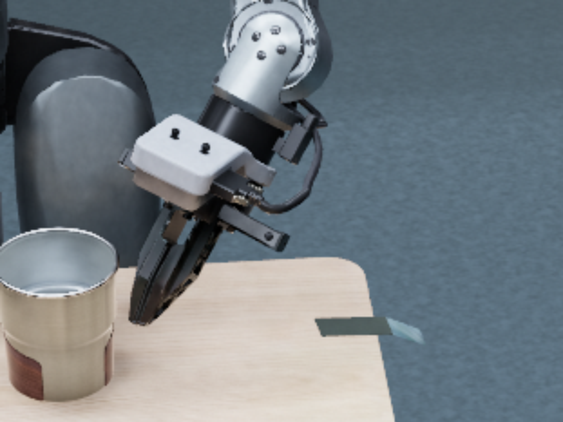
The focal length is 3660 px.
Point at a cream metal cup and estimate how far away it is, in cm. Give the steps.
Location: (69, 270)
Edges: (59, 228), (59, 402)
Size in pixels = 402 - 228 = 174 px
Real size: about 10.8 cm
Depth = focal length * real size / size in pixels = 3660 * 10.8 / 174 = 227.2 cm
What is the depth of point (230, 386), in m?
2.286
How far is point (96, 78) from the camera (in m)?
2.443
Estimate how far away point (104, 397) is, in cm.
227.2
